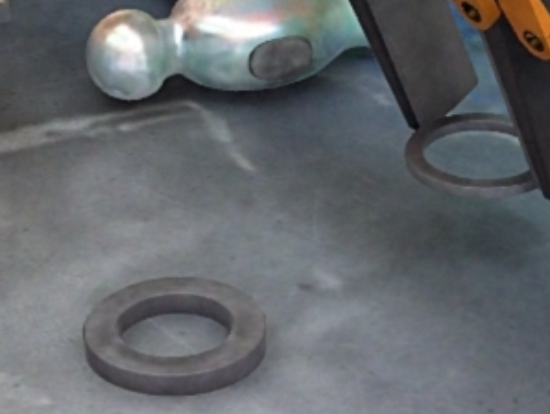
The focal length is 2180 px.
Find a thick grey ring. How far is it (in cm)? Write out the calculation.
Position in the image: (187, 370)
Endpoints: (83, 336), (267, 336)
Apparent span = 267 − 83 = 184 px
True span ≈ 4.4 cm
Distance from the camera = focal length × true span ÷ apparent span = 2180 × 4.4 ÷ 184 = 52.1 cm
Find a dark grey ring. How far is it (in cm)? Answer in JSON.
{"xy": [442, 183], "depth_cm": 53.4}
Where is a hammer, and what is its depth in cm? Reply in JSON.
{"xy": [229, 37], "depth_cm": 62.8}
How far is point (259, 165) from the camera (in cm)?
60.9
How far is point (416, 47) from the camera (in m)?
0.55
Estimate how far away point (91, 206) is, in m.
0.59
